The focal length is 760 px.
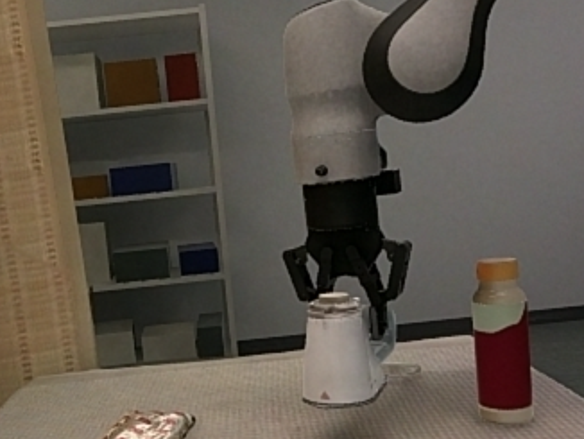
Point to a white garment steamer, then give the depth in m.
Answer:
(332, 377), 0.738 m

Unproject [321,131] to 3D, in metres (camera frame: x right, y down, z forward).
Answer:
(0.028, -0.086, 0.760)

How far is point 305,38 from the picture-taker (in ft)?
2.479

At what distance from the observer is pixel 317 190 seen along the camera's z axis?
30.60 inches

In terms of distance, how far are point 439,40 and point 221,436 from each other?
1.525 ft

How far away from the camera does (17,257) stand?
114.7 cm

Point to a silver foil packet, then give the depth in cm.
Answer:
[162, 430], 80.8 cm

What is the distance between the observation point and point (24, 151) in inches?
44.89

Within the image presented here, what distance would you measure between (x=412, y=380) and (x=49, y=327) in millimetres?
573

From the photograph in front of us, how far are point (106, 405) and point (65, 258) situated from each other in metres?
0.306

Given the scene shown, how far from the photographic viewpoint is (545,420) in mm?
819

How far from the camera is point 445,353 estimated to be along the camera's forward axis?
110.1 cm

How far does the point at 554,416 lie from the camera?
0.828 metres

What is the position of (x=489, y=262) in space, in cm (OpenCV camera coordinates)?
(20.0, 4.5, 80.5)

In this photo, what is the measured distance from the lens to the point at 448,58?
0.659m

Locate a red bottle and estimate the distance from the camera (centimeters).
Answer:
[504, 323], 79.6 centimeters
